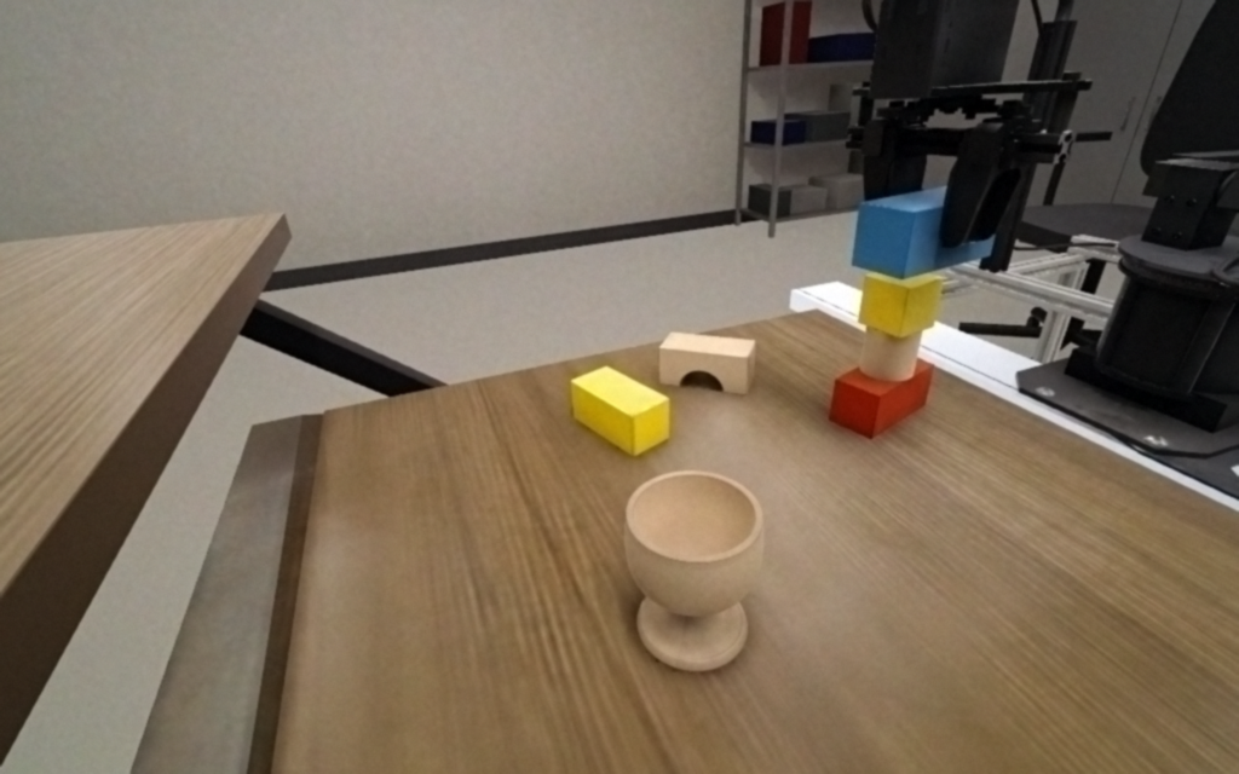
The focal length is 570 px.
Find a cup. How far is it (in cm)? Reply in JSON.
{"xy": [693, 579], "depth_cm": 18.1}
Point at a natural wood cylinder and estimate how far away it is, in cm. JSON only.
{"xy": [889, 363], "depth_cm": 32.6}
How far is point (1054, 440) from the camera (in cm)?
32.2
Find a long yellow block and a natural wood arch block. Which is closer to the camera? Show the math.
Long yellow block: pixel (630, 403), depth ≈ 32.6 cm
Natural wood arch block: pixel (708, 356), depth ≈ 38.0 cm
Depths: 32.6 < 38.0
Closer to the camera: long yellow block
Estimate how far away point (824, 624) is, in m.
0.222
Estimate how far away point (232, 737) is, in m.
0.194
